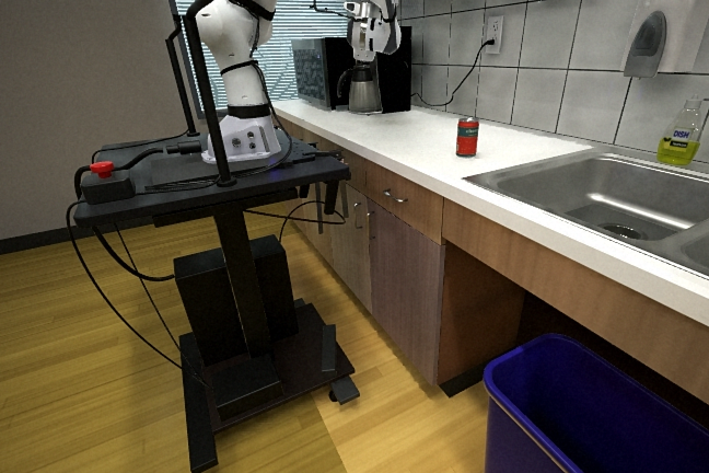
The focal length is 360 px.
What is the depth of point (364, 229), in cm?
141.6
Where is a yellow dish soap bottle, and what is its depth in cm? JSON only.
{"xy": [688, 118], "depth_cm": 84.9}
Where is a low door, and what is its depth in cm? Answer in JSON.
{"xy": [404, 279], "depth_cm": 122.5}
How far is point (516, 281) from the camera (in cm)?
76.7
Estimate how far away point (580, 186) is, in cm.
101.7
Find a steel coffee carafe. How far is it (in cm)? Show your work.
Pixel: (358, 95)
Edge pixels: (351, 69), (360, 112)
Size in pixels = √((360 − 351)² + (112 − 69)²) = 44 px
True size ≈ 19.9 cm
Depth = focal length × true size / size in pixels = 360 × 19.9 / 44 = 162.8 cm
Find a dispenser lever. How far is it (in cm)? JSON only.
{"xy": [648, 38], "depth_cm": 86.5}
